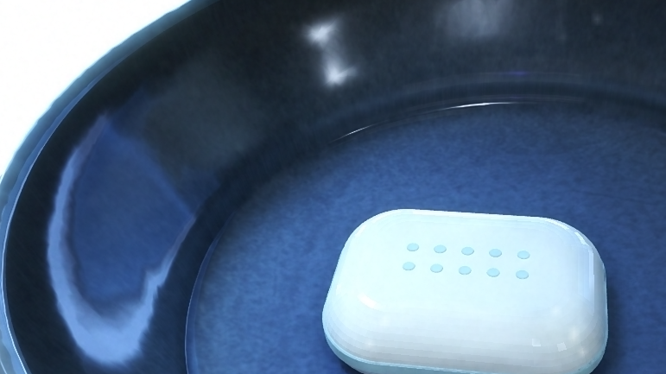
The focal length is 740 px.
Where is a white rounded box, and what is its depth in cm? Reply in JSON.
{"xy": [401, 299], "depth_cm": 15.2}
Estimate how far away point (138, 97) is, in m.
0.17
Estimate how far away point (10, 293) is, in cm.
11.7
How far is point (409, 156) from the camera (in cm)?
20.7
